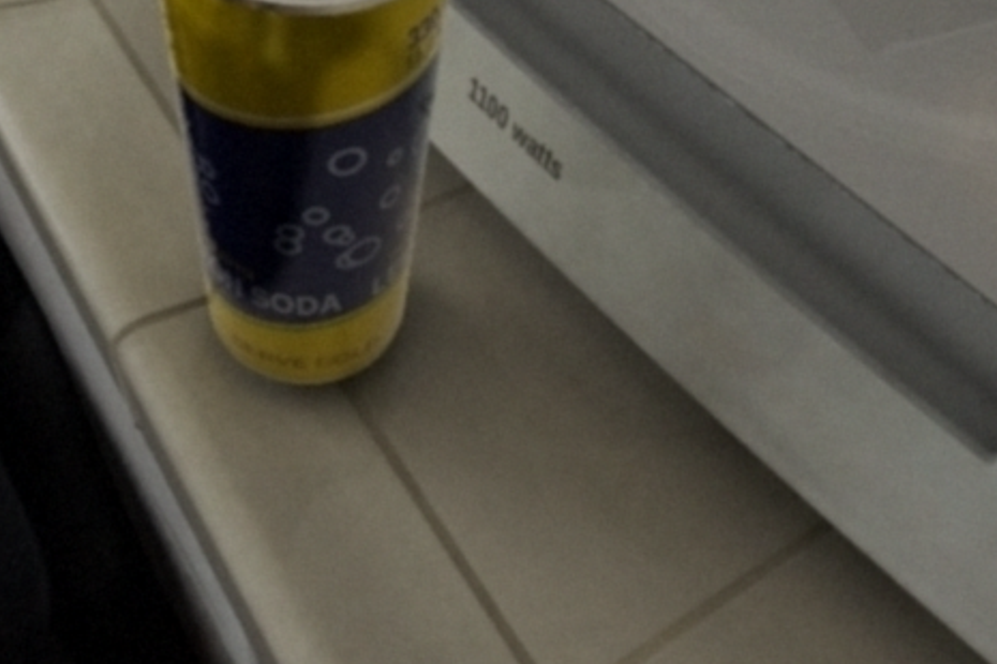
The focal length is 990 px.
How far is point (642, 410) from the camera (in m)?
0.30
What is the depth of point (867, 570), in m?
0.28
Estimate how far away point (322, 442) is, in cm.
28.9
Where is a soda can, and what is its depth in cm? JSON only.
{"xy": [277, 67], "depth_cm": 18.5}
